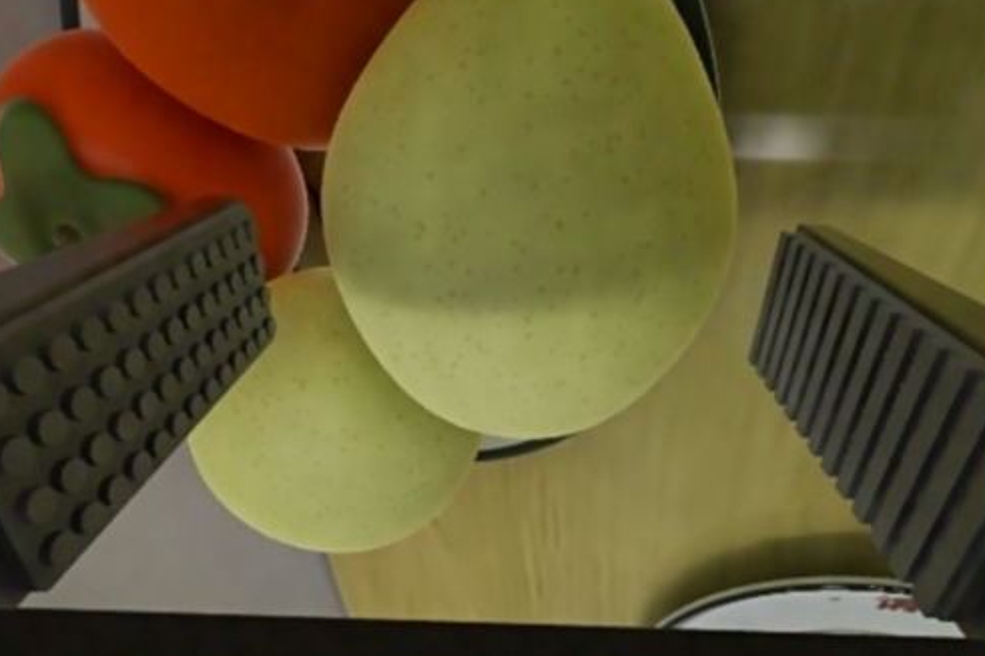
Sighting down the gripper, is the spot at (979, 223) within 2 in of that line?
No
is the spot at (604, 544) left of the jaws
No
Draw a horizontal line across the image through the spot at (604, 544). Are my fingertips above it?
Yes
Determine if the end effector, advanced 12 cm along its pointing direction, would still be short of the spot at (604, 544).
No
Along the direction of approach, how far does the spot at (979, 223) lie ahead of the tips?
2.7 cm
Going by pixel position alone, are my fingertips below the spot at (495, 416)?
No
